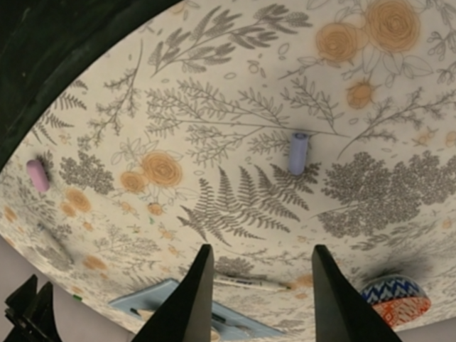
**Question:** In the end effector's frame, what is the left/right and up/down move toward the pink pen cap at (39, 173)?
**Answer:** 25.4 cm left, 3.0 cm up

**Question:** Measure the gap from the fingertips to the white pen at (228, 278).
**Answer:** approximately 19.7 cm

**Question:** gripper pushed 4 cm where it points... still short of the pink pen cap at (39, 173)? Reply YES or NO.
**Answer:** YES

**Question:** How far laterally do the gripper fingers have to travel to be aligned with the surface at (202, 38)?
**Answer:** 3.8 cm left

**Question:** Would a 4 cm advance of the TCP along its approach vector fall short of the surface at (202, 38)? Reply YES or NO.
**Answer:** YES

